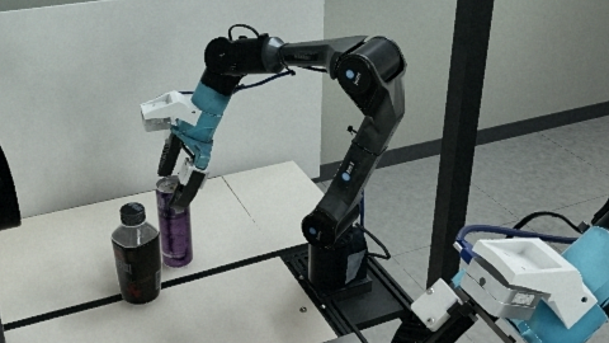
> The spot at x=117, y=123 from the black capped bottle at pixel x=141, y=275, distance? Round it.
About 0.4 meters.
> How much is the distance from the spot at x=240, y=324 to the spot at x=34, y=52? Round it.
About 0.6 meters.
> Quick sanity check: the black capped bottle at pixel x=141, y=275 more than 2.7 meters out from the camera? (yes/no)
No.
> Can you see whether the spot at x=88, y=81 or the spot at x=240, y=324 is farther from the camera?
The spot at x=88, y=81.
> Order the spot at x=192, y=36 and the spot at x=197, y=309 by distance to the camera: which is closest?
The spot at x=197, y=309.
> Need depth of the spot at x=117, y=123 from the camera. Round it.
About 1.4 meters.
